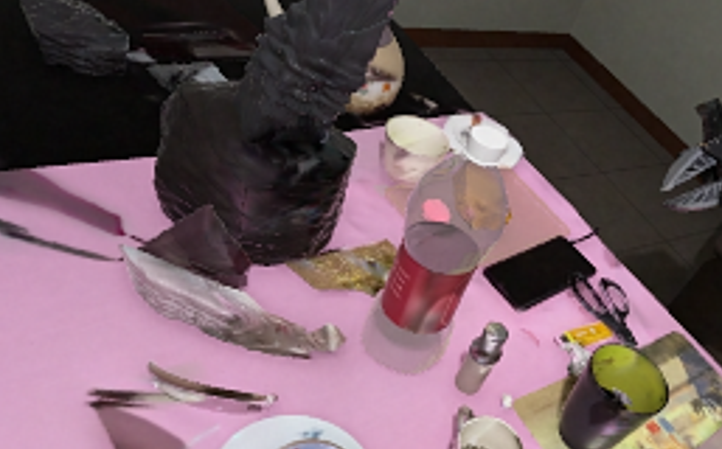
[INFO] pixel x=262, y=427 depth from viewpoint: 584 millimeters
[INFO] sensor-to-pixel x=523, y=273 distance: 825 millimeters
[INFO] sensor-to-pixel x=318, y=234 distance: 747 millimeters
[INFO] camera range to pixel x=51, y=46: 965 millimeters
